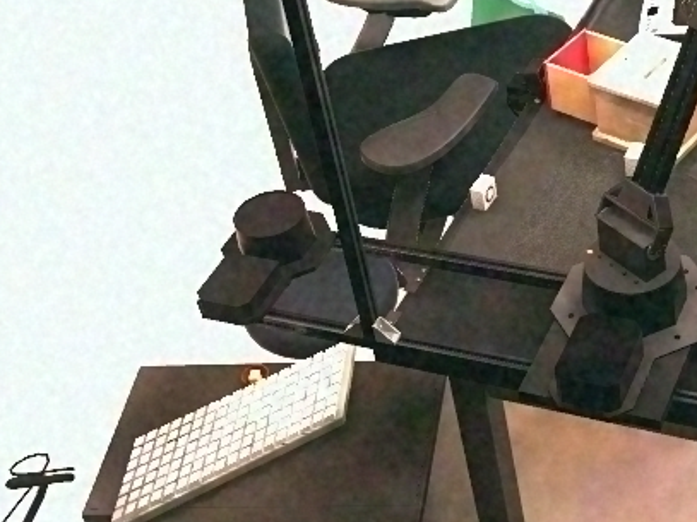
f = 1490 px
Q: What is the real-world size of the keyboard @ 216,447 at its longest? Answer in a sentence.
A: The physical length of the keyboard @ 216,447 comes to roughly 0.37 m.
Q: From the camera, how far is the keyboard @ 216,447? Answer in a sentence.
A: In this image, the depth of the keyboard @ 216,447 is roughly 2.16 m.
